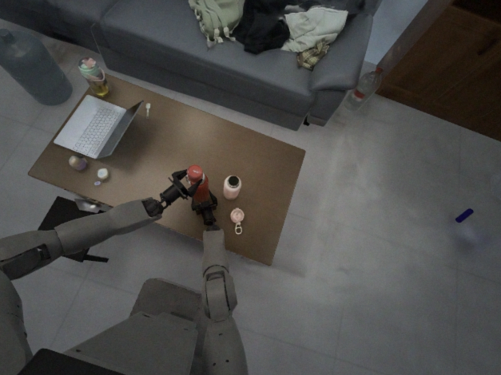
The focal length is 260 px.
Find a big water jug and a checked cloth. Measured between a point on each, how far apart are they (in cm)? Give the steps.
Big water jug: at (34, 76), depth ≈ 158.4 cm
Checked cloth: at (320, 50), depth ≈ 168.1 cm
Difference in the image plane ≈ 180.1 cm
Depth difference = 168.1 − 158.4 = 9.7 cm
Total distance = √(difference in the image plane² + depth difference²) = √(180.1² + 9.7²) = 180.4 cm
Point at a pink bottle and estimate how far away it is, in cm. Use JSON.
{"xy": [231, 181], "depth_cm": 129.4}
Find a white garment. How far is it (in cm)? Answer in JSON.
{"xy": [326, 29], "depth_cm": 164.0}
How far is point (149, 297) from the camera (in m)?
1.344
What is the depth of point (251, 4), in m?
1.673
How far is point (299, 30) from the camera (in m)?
1.719
